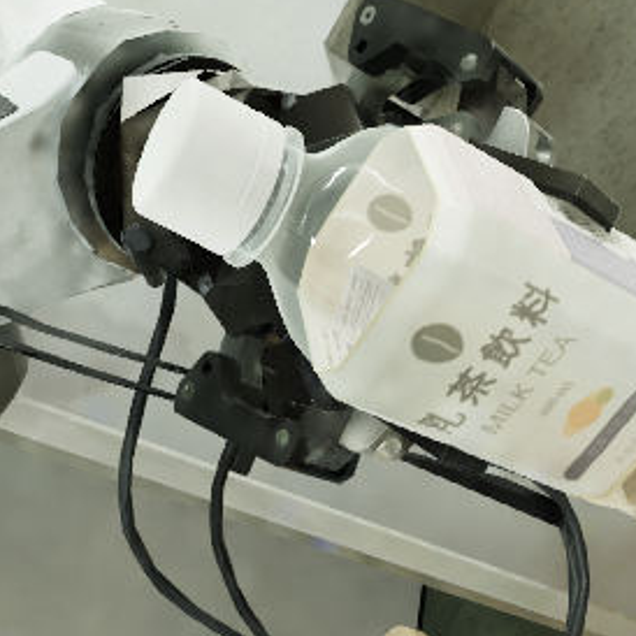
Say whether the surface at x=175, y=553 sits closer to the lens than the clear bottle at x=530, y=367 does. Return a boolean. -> False
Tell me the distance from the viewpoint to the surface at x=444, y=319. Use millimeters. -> Roughly 242 mm.
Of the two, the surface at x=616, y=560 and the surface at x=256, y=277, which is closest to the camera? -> The surface at x=256, y=277.
